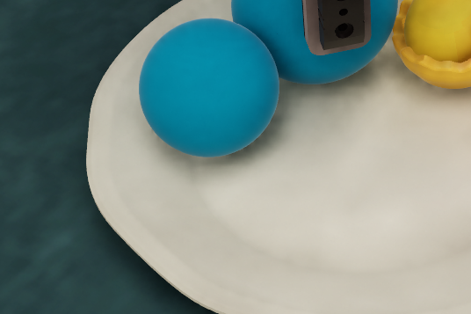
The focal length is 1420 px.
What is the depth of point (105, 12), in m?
0.597
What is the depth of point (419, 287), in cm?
45.8
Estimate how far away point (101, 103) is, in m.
0.530
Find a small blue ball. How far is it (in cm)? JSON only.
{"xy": [221, 67], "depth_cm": 48.8}
